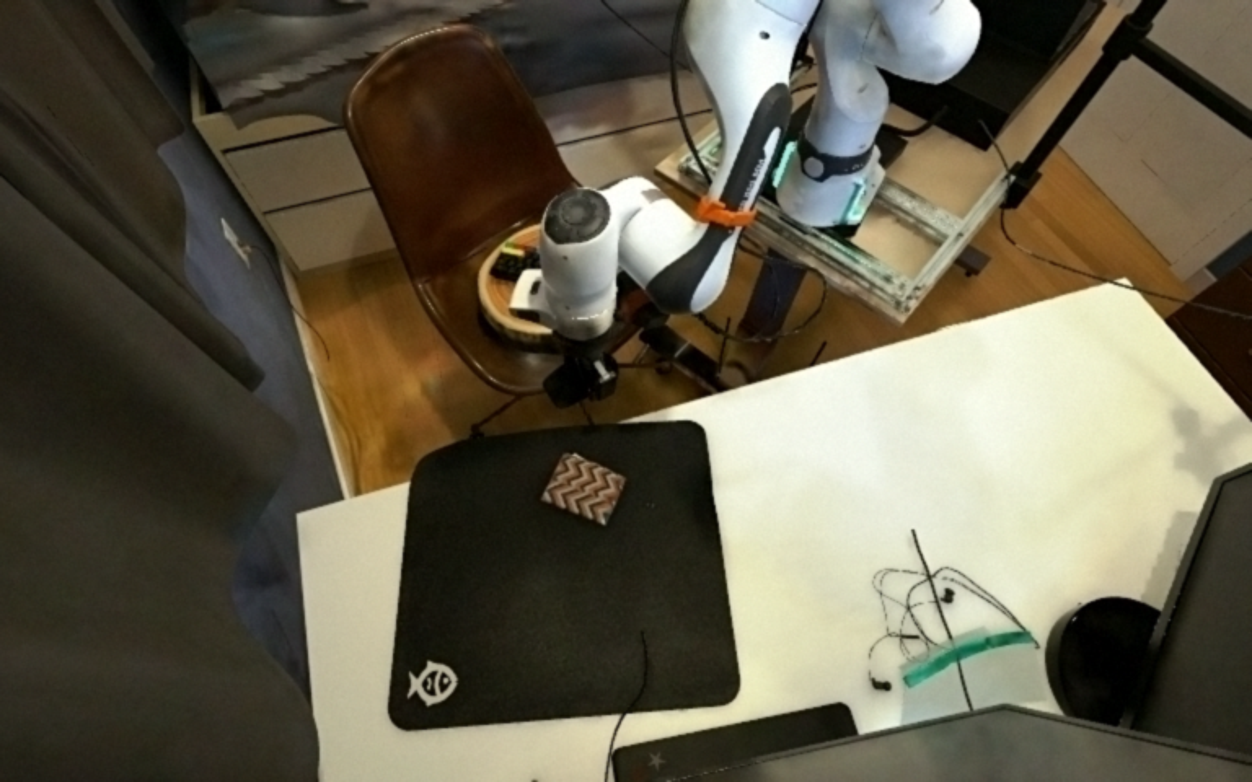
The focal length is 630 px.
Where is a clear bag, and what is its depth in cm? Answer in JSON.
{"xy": [1016, 668], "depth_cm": 83.8}
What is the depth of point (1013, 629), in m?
0.870
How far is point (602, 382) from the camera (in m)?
0.847
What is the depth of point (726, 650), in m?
0.840
